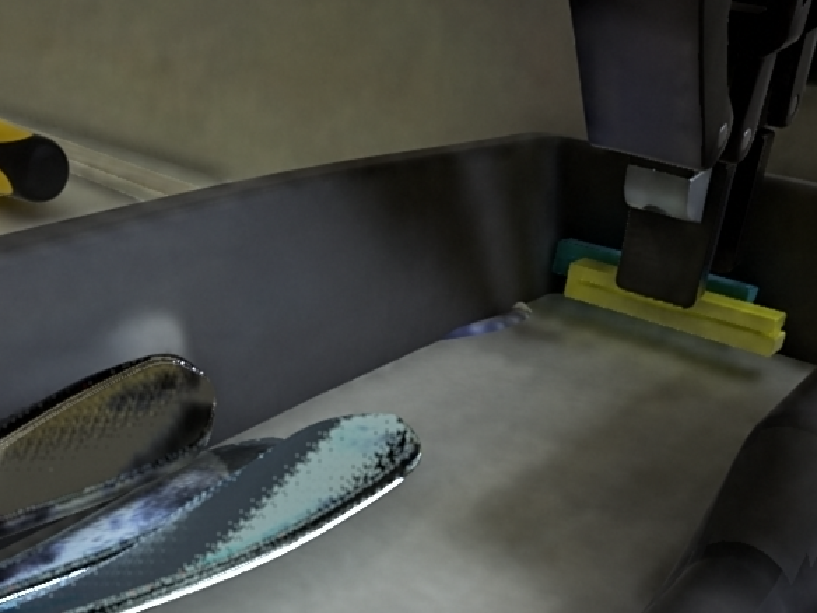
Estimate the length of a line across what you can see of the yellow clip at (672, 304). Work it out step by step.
True size ~ 5.8 cm
Edge pixels: (568, 275), (784, 337)
Apparent size = sqrt((784 - 568)**2 + (337 - 275)**2) = 225 px
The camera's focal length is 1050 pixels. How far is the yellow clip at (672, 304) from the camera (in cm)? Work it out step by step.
Depth = focal length * true size / apparent size = 1050 * 5.8 / 225 = 27.1 cm
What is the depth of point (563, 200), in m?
0.319
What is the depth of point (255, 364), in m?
0.216
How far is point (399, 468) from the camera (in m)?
0.175
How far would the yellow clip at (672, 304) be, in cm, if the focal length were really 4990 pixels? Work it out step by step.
Depth = focal length * true size / apparent size = 4990 * 5.8 / 225 = 128.6 cm
